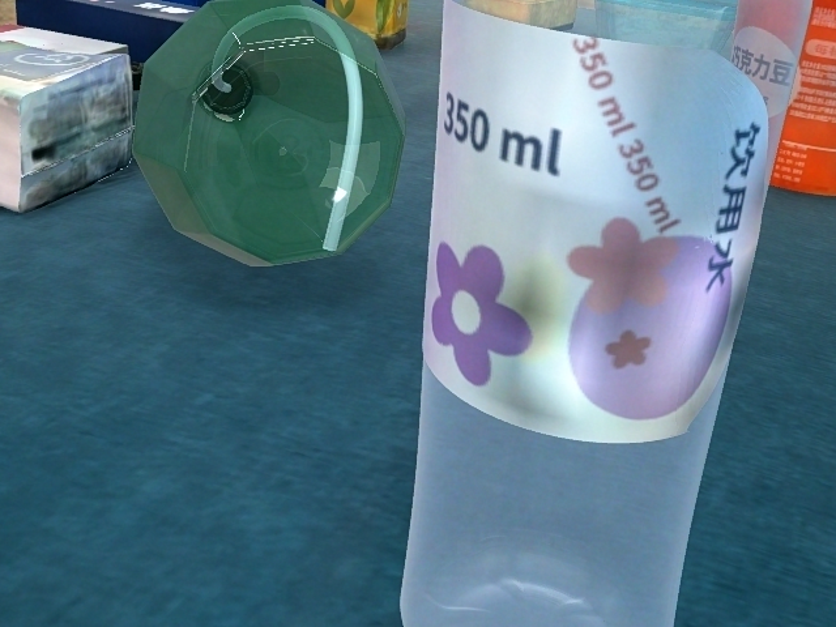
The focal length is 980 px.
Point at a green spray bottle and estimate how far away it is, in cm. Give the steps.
Location: (312, 160)
Edge pixels: (133, 133), (406, 133)
Size in the image = 406 − 133 = 273 px
Real size ≈ 9.6 cm
Distance from the camera = focal length × real size ÷ size in the image = 980 × 9.6 ÷ 273 = 34.5 cm
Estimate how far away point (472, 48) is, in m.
0.14
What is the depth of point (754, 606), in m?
0.23
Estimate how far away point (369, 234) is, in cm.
41.3
